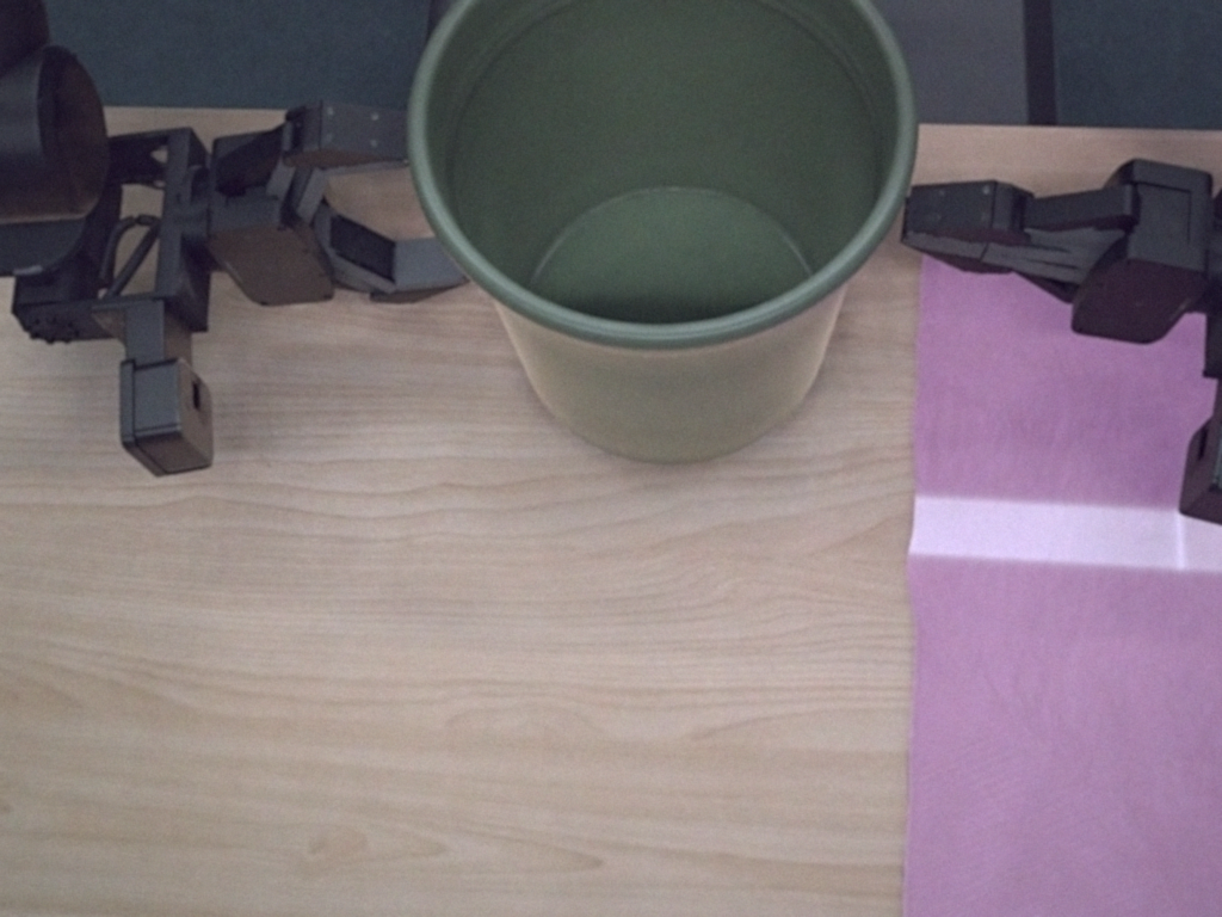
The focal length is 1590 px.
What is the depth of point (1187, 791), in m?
0.746
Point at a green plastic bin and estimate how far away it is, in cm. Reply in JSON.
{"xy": [781, 139], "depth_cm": 80.6}
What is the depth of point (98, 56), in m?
1.718
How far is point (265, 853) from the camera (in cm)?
76.4
